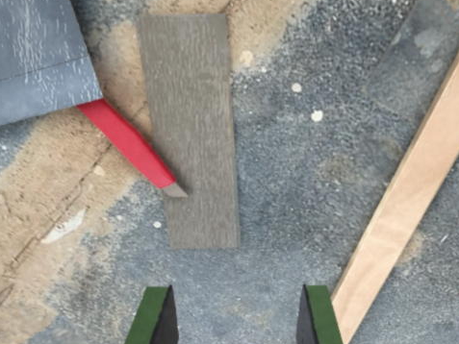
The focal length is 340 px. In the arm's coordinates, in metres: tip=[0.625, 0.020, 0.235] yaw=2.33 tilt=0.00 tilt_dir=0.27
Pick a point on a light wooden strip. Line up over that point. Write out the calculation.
Light wooden strip: pixel (390, 221)
Spot straight below the gripper: (248, 150)
Gap right in the image: about 0.124 m
Gap up in the image: about -0.063 m
Image right, in the arm's axes = (cos(yaw), sin(yaw)) = (cos(2.33), sin(2.33)) = (-0.688, 0.725)
Image up, in the arm's axes = (-sin(yaw), cos(yaw)) = (-0.725, -0.688)
Move = gap right * image right + gap up * image up = 0.124 * (-0.688, 0.725) + (-0.063) * (-0.725, -0.688) = (-0.040, 0.133) m
Target = tip + move = (0.625, 0.020) + (-0.040, 0.133) = (0.585, 0.153) m
Distance to move = sqrt((-0.040)^2 + 0.133^2) = 0.139 m
Lined up before moving (within 0.02 m)? 0.139 >= 0.02, so no
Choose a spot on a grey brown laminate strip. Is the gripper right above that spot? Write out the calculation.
Grey brown laminate strip: pixel (198, 62)
Spot straight below the gripper: (248, 150)
Gap right in the image: about -0.037 m
Gap up in the image: about 0.070 m
Image right, in the arm's axes = (cos(yaw), sin(yaw)) = (cos(2.33), sin(2.33)) = (-0.688, 0.725)
Image up, in the arm's axes = (-sin(yaw), cos(yaw)) = (-0.725, -0.688)
Move = gap right * image right + gap up * image up = -0.037 * (-0.688, 0.725) + 0.070 * (-0.725, -0.688) = (-0.025, -0.075) m
Target = tip + move = (0.625, 0.020) + (-0.025, -0.075) = (0.600, -0.055) m
Distance to move = sqrt((-0.025)^2 + (-0.075)^2) = 0.079 m
Lined up (within 0.02 m)? 0.079 >= 0.02, so no
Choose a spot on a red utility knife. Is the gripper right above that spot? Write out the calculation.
Red utility knife: pixel (108, 113)
Spot straight below the gripper: (248, 150)
Gap right in the image: about -0.107 m
Gap up in the image: about 0.034 m
Image right, in the arm's axes = (cos(yaw), sin(yaw)) = (cos(2.33), sin(2.33)) = (-0.688, 0.725)
Image up, in the arm's axes = (-sin(yaw), cos(yaw)) = (-0.725, -0.688)
Move = gap right * image right + gap up * image up = -0.107 * (-0.688, 0.725) + 0.034 * (-0.725, -0.688) = (0.049, -0.101) m
Target = tip + move = (0.625, 0.020) + (0.049, -0.101) = (0.674, -0.081) m
Distance to move = sqrt(0.049^2 + (-0.101)^2) = 0.112 m
Lined up (within 0.02 m)? 0.112 >= 0.02, so no
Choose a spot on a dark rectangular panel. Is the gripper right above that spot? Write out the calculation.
Dark rectangular panel: pixel (63, 79)
Spot straight below the gripper: (248, 150)
Gap right in the image: about -0.130 m
Gap up in the image: about 0.061 m
Image right, in the arm's axes = (cos(yaw), sin(yaw)) = (cos(2.33), sin(2.33)) = (-0.688, 0.725)
Image up, in the arm's axes = (-sin(yaw), cos(yaw)) = (-0.725, -0.688)
Move = gap right * image right + gap up * image up = -0.130 * (-0.688, 0.725) + 0.061 * (-0.725, -0.688) = (0.045, -0.136) m
Target = tip + move = (0.625, 0.020) + (0.045, -0.136) = (0.670, -0.116) m
Distance to move = sqrt(0.045^2 + (-0.136)^2) = 0.143 m
Lined up (within 0.02 m)? 0.143 >= 0.02, so no
